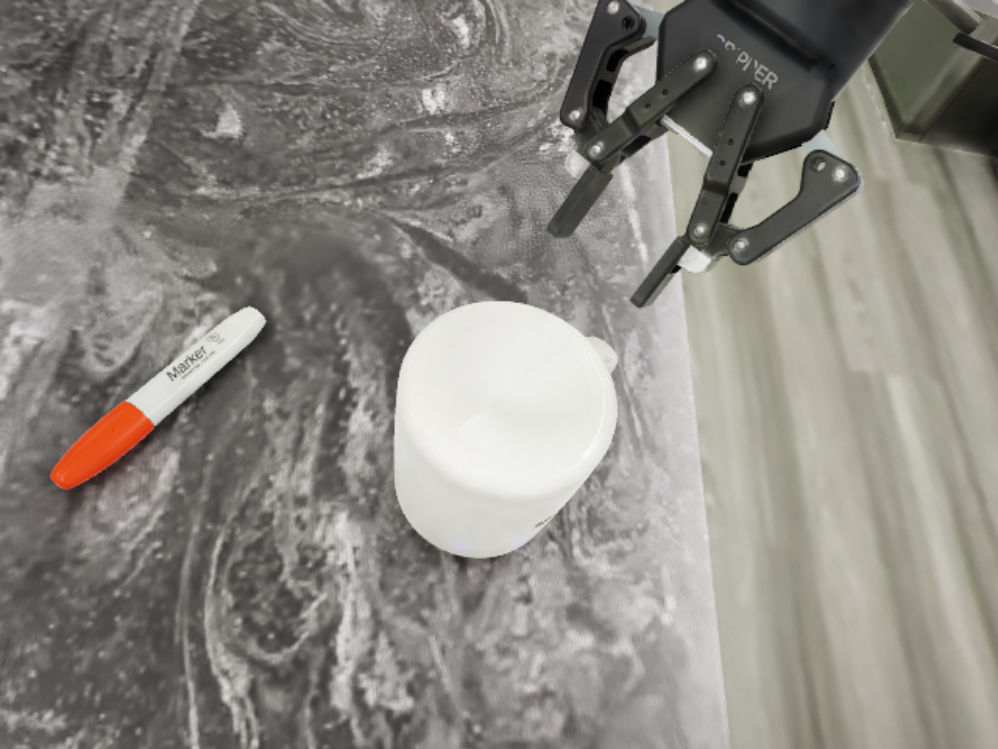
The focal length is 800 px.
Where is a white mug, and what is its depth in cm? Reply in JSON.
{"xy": [523, 395], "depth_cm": 35.4}
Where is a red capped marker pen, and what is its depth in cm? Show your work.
Pixel: (203, 362)
Edge pixels: (142, 411), (260, 313)
Size in the image = sqrt((260 - 142)^2 + (411 - 313)^2) = 153 px
Actual size: about 8.6 cm
Depth = focal length * actual size / size in the image = 800 * 8.6 / 153 = 45.0 cm
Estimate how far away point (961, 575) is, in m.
1.60
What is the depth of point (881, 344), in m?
1.88
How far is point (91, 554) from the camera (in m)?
0.39
